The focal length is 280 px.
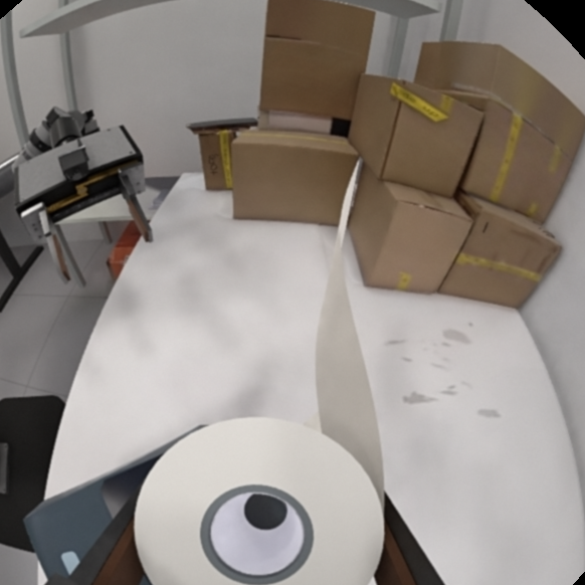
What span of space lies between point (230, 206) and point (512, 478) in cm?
80.8

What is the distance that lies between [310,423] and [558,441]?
54.4 centimetres

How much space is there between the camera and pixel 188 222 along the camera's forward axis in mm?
592

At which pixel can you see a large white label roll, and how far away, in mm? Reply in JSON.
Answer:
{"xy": [321, 532], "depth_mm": 47}

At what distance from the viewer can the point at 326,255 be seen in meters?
0.56

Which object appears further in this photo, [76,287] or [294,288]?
[76,287]

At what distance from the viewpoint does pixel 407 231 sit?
0.42 metres

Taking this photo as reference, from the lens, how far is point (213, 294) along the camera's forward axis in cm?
45.1

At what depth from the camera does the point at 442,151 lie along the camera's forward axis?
378 mm

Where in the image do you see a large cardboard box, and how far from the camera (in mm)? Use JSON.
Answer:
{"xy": [305, 184], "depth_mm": 558}

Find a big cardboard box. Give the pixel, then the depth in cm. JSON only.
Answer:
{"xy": [333, 41], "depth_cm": 43.3}

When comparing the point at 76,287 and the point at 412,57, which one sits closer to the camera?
the point at 412,57

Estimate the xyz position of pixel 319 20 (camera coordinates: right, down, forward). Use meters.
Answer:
(0.070, -0.586, 0.393)

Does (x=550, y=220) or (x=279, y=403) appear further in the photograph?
(x=550, y=220)

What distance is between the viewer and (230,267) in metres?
0.50

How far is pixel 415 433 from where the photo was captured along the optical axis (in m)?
0.32

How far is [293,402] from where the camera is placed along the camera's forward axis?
0.34 m

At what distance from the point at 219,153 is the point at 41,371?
4.275 ft

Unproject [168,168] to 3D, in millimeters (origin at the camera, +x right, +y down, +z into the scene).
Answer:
(-687, -720, 1363)

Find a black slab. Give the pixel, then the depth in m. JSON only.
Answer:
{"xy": [211, 126], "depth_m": 0.558}

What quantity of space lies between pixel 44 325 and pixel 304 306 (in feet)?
5.04
